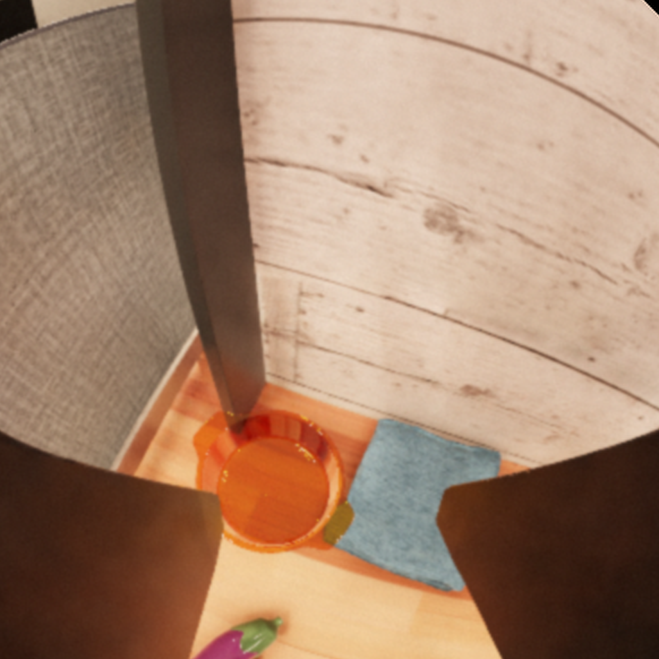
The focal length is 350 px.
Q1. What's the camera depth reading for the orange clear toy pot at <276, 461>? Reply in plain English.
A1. About 219 mm.

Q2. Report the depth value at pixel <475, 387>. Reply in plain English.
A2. That's 181 mm.

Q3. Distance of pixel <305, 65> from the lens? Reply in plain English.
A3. 86 mm or so.

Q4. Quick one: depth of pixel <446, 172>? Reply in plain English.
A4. Roughly 101 mm.

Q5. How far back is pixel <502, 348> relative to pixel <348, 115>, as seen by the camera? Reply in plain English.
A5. It's 55 mm deeper.

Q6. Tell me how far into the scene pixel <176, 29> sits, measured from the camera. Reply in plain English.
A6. The depth is 61 mm.

